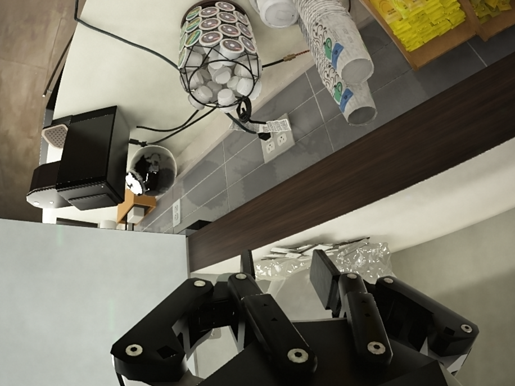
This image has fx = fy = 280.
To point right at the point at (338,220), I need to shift 6.1 cm to the right and 0.9 cm up.
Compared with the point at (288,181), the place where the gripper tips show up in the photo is lower.
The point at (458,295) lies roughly 39.6 cm from the fingertips.
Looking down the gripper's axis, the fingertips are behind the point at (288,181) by 11.4 cm.
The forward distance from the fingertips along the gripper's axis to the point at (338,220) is 6.3 cm.
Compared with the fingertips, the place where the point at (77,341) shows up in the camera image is lower.
